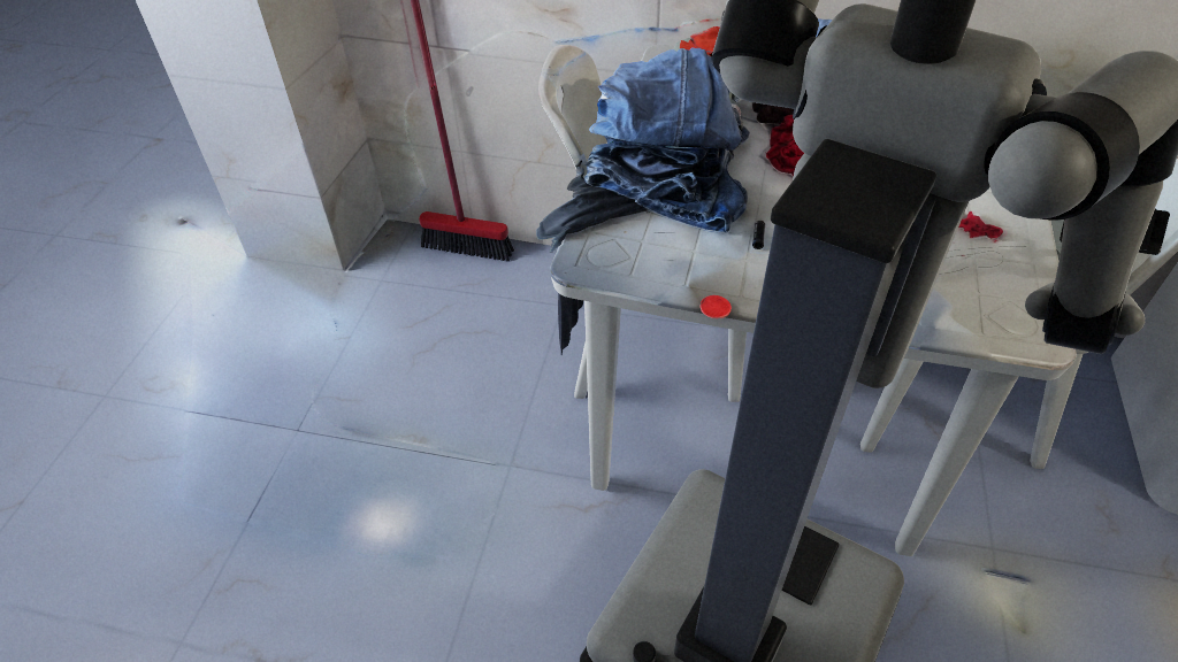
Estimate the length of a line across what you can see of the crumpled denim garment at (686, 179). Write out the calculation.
Real size ~ 31.3 cm
Edges: (592, 148), (747, 200)
Apparent size = sqrt((747 - 592)**2 + (200 - 148)**2) = 163 px
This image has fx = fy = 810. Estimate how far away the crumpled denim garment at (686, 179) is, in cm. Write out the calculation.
Distance = focal length * real size / apparent size = 810 * 31.3 / 163 = 155.5 cm
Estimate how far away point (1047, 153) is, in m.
0.645
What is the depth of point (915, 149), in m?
0.754
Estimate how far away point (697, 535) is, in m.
1.624
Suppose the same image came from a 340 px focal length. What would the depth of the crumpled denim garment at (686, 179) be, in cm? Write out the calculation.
Distance = focal length * real size / apparent size = 340 * 31.3 / 163 = 65.3 cm
